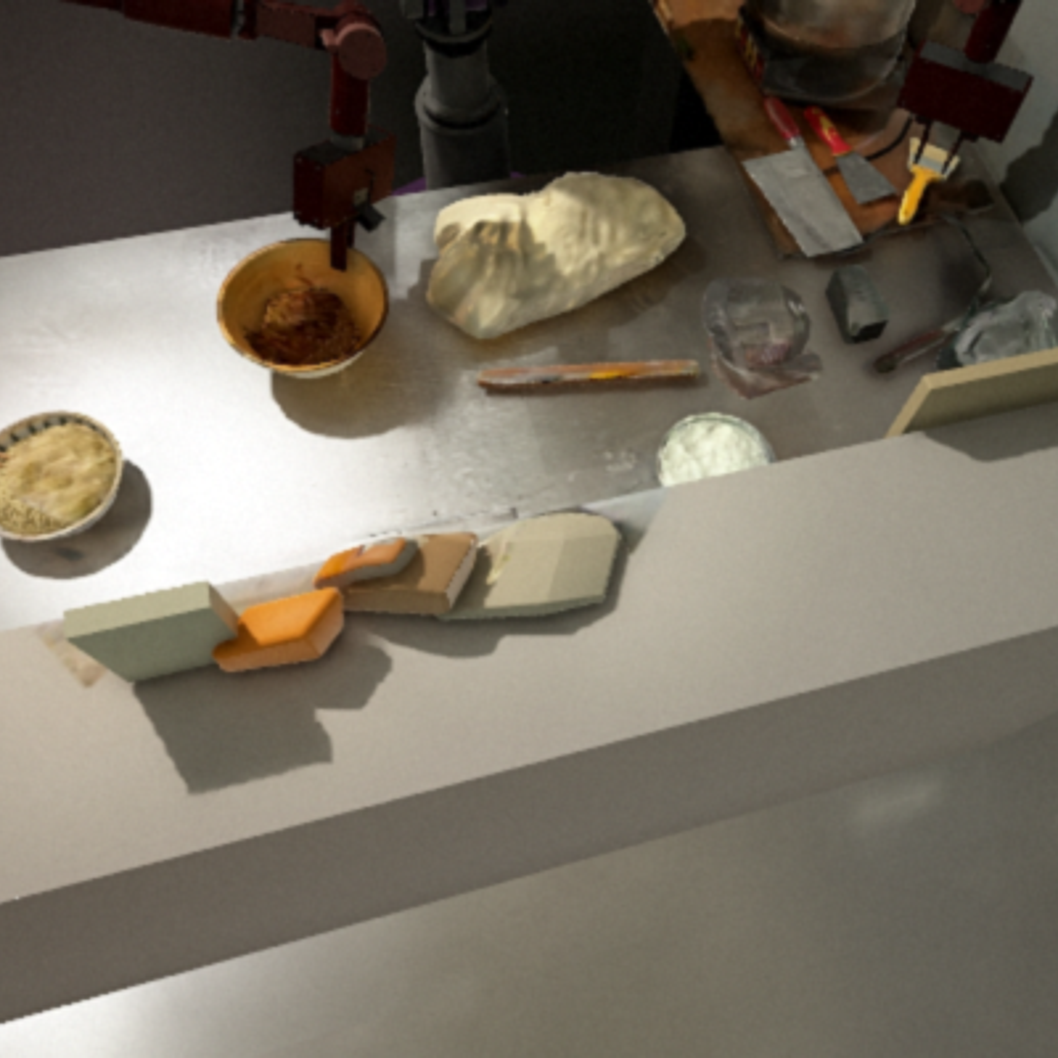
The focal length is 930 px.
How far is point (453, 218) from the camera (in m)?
1.347
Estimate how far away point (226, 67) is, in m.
2.655
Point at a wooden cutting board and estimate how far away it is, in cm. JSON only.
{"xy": [728, 80], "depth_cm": 157.2}
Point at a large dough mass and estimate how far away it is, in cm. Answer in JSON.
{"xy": [588, 226], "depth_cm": 129.9}
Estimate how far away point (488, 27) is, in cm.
148.0
